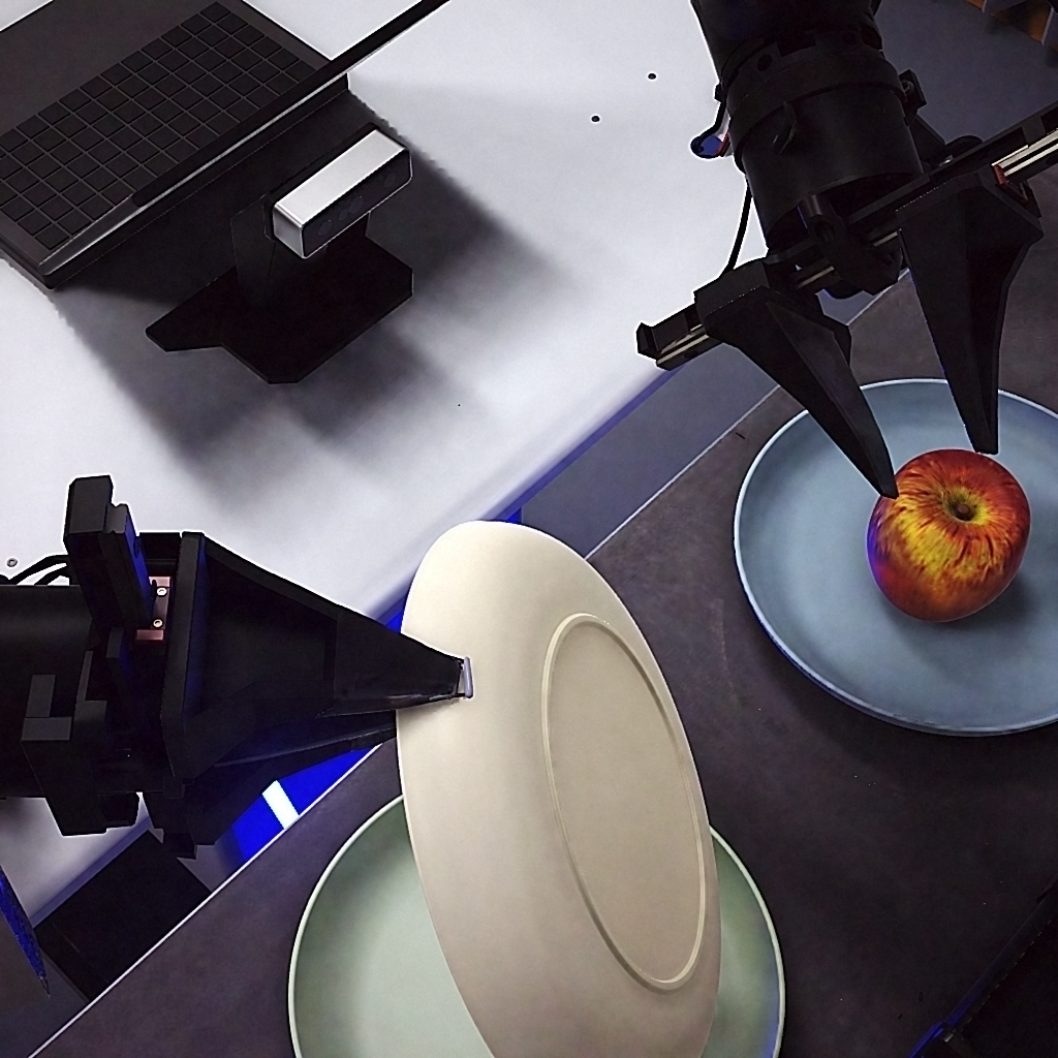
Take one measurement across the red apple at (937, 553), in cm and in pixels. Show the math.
Physical size ≈ 7.9 cm
Edges: (907, 614), (986, 456)
Apparent size = √((986 - 907)² + (614 - 456)²) = 177 px
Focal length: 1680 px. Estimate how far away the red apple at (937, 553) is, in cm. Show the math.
Distance = focal length × physical size / apparent size = 1680 × 7.9 / 177 = 75.0 cm
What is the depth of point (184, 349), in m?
0.872
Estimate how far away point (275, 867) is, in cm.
70.9
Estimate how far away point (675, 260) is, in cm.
90.9
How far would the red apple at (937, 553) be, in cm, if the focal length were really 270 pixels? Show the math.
Distance = focal length × physical size / apparent size = 270 × 7.9 / 177 = 12.1 cm
